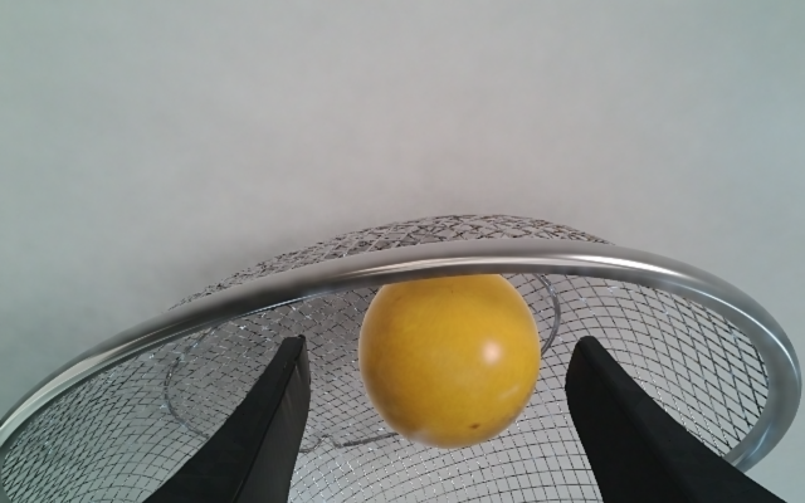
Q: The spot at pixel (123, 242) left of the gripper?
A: yep
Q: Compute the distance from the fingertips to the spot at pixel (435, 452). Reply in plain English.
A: 187 mm, roughly.
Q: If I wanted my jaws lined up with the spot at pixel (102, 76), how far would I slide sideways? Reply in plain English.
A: From here, 96 mm left.
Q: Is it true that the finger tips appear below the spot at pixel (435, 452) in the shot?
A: Nope.
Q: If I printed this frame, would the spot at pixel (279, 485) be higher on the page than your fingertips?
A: Nope.
